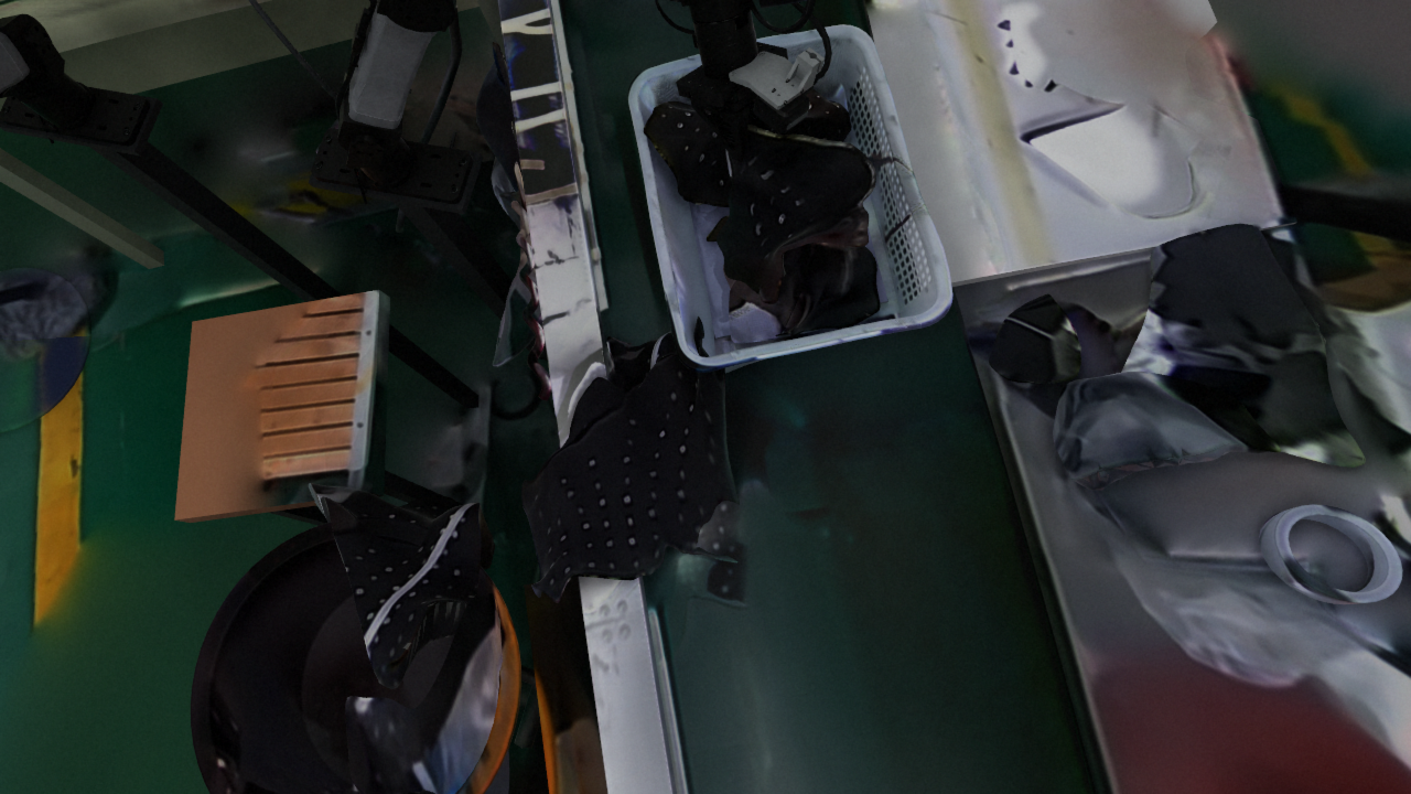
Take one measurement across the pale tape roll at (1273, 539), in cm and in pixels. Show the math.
Actual size ≈ 9.8 cm
Edges: (1309, 597), (1352, 512)
Apparent size = sqrt((1352 - 1309)^2 + (597 - 512)^2) = 95 px
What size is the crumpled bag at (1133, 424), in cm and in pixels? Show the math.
Actual size ≈ 20.0 cm
Edges: (1054, 442), (1239, 402)
Apparent size = sqrt((1239 - 1054)^2 + (442 - 402)^2) = 189 px
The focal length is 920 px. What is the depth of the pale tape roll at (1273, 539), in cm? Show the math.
Depth = focal length * actual size / apparent size = 920 * 9.8 / 95 = 94.9 cm
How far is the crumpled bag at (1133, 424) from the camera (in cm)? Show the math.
Depth = focal length * actual size / apparent size = 920 * 20.0 / 189 = 97.4 cm
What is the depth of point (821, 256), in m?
1.125
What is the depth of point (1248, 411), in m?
1.003
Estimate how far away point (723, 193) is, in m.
1.145
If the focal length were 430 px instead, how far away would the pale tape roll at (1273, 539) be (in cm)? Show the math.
Depth = focal length * actual size / apparent size = 430 * 9.8 / 95 = 44.4 cm
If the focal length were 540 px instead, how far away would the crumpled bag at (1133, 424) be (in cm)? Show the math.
Depth = focal length * actual size / apparent size = 540 * 20.0 / 189 = 57.1 cm
